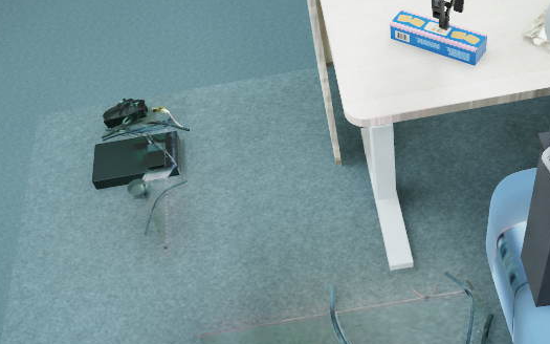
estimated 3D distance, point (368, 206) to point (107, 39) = 4.6 feet.
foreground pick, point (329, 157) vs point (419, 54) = Point (419, 54).
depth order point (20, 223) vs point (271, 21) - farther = Point (271, 21).
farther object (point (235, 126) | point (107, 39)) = Point (107, 39).
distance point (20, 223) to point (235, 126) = 2.7 feet.
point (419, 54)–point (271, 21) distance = 4.7 feet.
